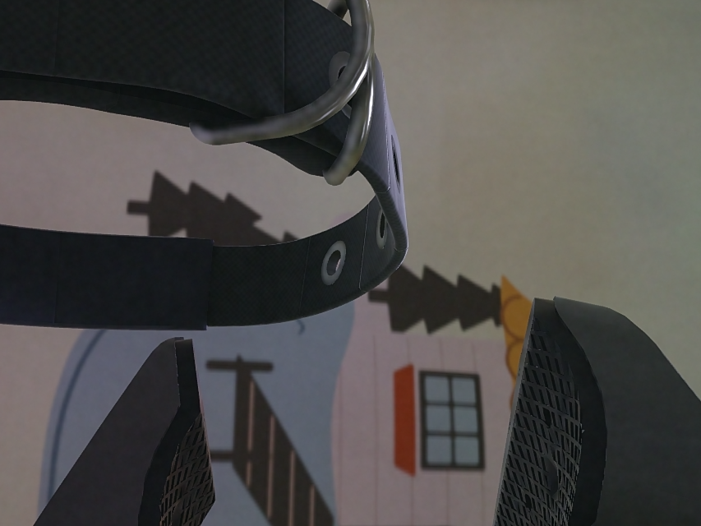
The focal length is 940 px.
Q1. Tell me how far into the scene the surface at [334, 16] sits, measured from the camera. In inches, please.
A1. I'd say 5in.

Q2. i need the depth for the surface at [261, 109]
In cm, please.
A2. 11cm, roughly.

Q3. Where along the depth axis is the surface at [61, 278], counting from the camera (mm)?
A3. It's roughly 208mm from the lens.

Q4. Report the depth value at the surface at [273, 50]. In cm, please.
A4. Around 11cm.

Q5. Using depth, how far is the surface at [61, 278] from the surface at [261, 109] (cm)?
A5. It's about 12cm.

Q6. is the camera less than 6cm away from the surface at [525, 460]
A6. No

